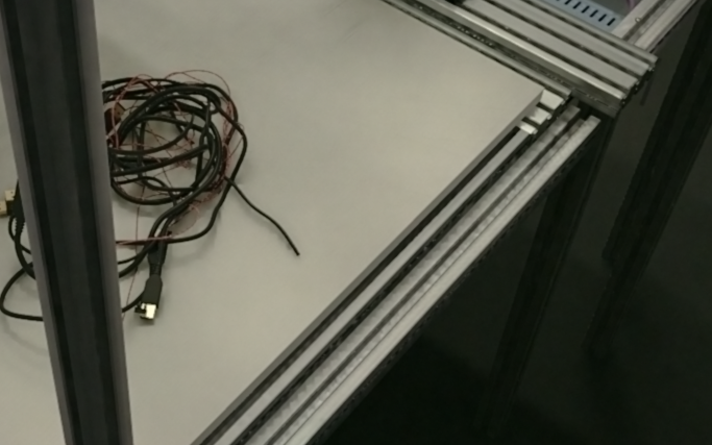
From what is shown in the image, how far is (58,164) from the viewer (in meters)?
0.457

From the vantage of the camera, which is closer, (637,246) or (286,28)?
(286,28)

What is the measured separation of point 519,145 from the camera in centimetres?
121.0

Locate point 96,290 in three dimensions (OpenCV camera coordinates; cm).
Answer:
(-12.5, 3.3, 55.0)

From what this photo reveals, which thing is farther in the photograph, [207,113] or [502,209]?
[502,209]

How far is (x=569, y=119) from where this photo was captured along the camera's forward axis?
1271 mm

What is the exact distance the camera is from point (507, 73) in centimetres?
125.1

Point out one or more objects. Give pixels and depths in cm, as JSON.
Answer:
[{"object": "long black data cable", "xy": [154, 257], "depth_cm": 103.1}]

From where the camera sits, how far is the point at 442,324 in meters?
1.967

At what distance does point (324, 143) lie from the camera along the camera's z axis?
115.8 cm

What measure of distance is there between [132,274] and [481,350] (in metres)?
1.012

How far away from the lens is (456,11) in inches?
51.57

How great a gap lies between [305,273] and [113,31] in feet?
1.260

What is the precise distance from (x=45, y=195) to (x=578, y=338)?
1.596 m

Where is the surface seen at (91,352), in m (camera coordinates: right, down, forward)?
(-0.130, 0.064, 0.564)

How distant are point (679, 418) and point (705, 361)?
0.131 meters

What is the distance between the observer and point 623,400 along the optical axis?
1905 millimetres

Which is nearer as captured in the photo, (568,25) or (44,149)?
(44,149)
